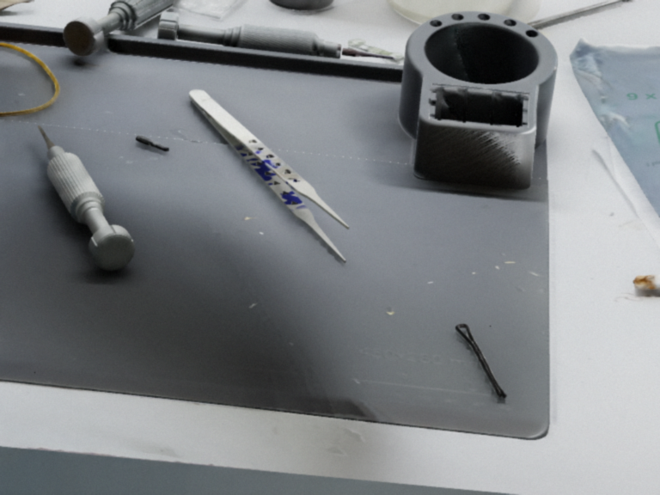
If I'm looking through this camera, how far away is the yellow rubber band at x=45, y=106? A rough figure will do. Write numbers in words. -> one hundred eight centimetres
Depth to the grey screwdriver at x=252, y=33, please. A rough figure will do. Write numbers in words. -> one hundred fourteen centimetres
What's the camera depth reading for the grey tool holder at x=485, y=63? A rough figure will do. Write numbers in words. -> one hundred eleven centimetres
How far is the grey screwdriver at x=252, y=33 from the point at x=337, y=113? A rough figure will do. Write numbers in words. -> seven centimetres
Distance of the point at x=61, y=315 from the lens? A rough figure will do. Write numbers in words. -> ninety-three centimetres
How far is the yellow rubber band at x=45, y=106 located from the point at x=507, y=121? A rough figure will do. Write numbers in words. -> twenty-one centimetres
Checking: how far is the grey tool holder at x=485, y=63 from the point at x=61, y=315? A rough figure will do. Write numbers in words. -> twenty-eight centimetres
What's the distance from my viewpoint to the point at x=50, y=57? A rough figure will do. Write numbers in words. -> one hundred twelve centimetres
